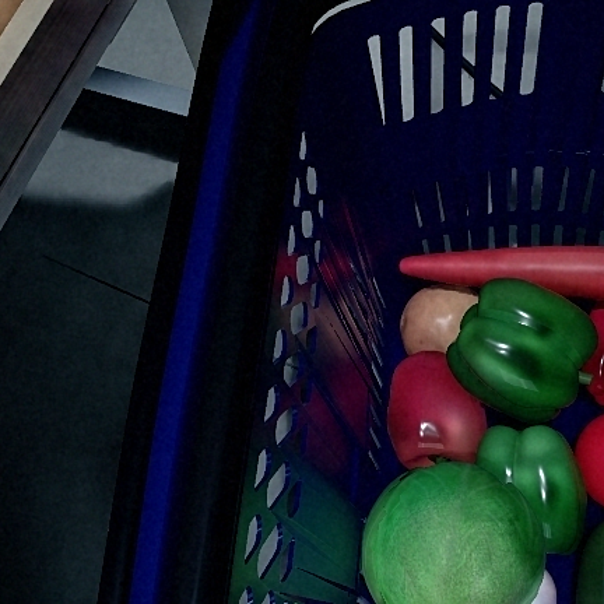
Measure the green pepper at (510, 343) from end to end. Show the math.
Actual size ≈ 9.3 cm
Edge pixels: (461, 319), (591, 384)
Size in the image = √((591 − 461)² + (384 − 319)²) = 145 px
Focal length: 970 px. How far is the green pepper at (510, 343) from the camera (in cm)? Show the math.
Distance = focal length × actual size / size in the image = 970 × 9.3 / 145 = 62.2 cm
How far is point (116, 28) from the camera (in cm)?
40.4
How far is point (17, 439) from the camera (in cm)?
75.8
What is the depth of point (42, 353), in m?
0.787
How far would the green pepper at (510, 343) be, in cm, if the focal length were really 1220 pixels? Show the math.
Distance = focal length × actual size / size in the image = 1220 × 9.3 / 145 = 78.2 cm
